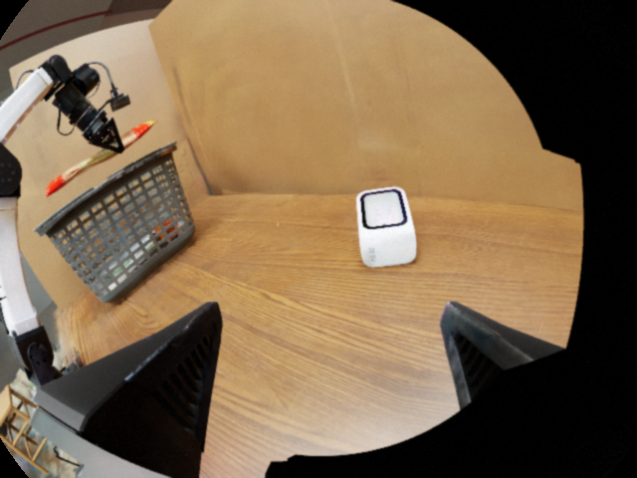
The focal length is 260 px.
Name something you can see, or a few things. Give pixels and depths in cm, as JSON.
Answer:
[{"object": "rounded white box", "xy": [395, 230], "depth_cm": 39.1}, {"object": "grey plastic basket", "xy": [133, 168], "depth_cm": 46.9}]

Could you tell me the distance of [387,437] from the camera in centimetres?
19.8

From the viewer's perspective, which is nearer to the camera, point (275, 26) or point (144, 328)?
point (144, 328)

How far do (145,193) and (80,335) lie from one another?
414mm

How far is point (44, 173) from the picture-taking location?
1.533ft

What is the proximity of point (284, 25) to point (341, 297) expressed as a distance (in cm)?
61.8

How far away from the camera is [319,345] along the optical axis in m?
0.319

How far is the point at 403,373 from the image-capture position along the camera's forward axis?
0.255 m

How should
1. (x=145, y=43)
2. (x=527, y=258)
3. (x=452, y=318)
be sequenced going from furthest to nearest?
(x=145, y=43) → (x=527, y=258) → (x=452, y=318)

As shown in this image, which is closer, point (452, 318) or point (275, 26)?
point (452, 318)

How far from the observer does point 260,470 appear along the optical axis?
188 mm

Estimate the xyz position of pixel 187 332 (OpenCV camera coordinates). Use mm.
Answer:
(-43, 31, 74)

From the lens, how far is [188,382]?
0.075 m

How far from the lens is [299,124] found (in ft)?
2.088

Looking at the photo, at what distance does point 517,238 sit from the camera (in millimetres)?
375

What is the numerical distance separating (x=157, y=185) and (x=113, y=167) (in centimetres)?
35.9

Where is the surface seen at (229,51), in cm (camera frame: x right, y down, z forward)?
(-25.8, -54.4, 58.2)

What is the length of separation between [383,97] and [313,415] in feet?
1.877
